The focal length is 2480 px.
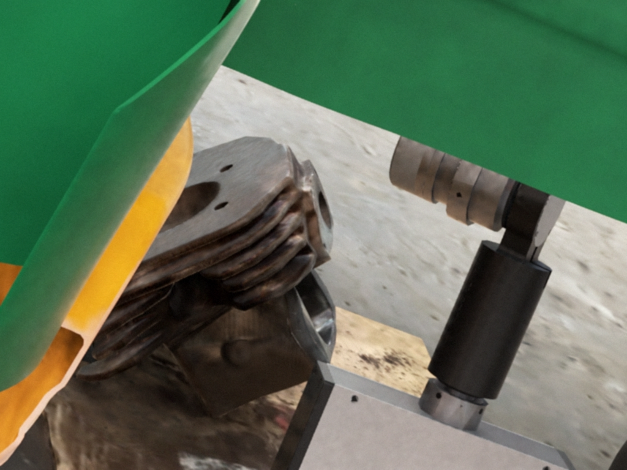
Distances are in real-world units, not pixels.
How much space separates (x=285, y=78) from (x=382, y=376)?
2.715ft

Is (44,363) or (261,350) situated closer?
(44,363)

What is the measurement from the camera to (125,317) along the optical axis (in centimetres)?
157.0

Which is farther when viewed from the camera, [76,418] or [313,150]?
[313,150]

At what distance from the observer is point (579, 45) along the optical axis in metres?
1.002

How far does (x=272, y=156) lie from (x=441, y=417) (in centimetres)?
32.5

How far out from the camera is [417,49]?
100.4 centimetres

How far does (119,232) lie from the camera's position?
823mm

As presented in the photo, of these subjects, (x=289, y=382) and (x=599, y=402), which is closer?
(x=289, y=382)

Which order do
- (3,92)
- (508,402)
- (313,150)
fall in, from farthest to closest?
(313,150), (508,402), (3,92)

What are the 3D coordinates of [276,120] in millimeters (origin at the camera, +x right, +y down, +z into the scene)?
(-34, -103, 2248)

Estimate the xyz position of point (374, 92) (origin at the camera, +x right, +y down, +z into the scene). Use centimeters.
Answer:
(2.5, -5.8, 101.4)

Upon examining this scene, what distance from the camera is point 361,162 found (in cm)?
225.6

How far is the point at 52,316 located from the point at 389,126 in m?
0.270

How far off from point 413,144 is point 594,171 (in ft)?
1.064

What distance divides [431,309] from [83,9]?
1.277 metres

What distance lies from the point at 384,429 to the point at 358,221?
2.563 ft

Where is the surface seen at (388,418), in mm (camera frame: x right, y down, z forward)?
(41, 100, 1346)

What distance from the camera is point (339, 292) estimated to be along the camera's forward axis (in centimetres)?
196.0

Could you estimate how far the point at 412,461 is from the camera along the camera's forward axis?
135.3 cm

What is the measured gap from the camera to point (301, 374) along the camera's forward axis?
1617 mm

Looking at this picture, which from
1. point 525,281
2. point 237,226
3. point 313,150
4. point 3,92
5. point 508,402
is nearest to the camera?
point 3,92

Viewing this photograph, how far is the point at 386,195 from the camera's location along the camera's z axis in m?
2.210
